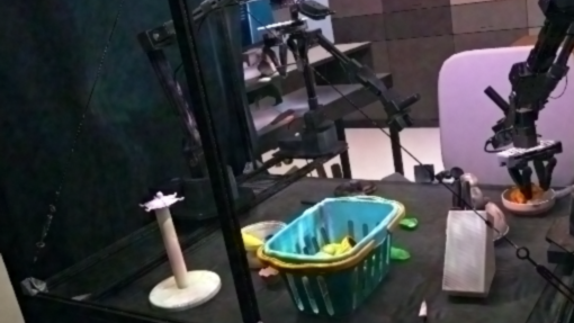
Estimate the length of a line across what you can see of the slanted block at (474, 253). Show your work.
Actual span ≈ 8.8 cm
Opposite edges: (445, 251), (494, 255)
Span in pixels = √((494 - 445)² + (255 - 251)²) = 49 px
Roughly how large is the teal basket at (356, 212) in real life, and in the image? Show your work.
Actual span ≈ 26.2 cm
Opposite edges: (288, 293), (400, 203)
Span in pixels = √((400 - 288)² + (293 - 203)²) = 144 px
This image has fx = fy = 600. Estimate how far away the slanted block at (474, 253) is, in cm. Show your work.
Distance from the camera = focal length × actual span / span in pixels = 600 × 8.8 / 49 = 107.8 cm
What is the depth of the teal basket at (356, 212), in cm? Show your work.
Distance from the camera = focal length × actual span / span in pixels = 600 × 26.2 / 144 = 109.2 cm
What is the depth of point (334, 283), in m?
0.967
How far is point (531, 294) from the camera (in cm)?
99.5
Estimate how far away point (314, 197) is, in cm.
159.7
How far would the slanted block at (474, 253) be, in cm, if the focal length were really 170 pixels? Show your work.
Distance from the camera = focal length × actual span / span in pixels = 170 × 8.8 / 49 = 30.5 cm
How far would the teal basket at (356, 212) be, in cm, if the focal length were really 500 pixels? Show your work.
Distance from the camera = focal length × actual span / span in pixels = 500 × 26.2 / 144 = 91.0 cm
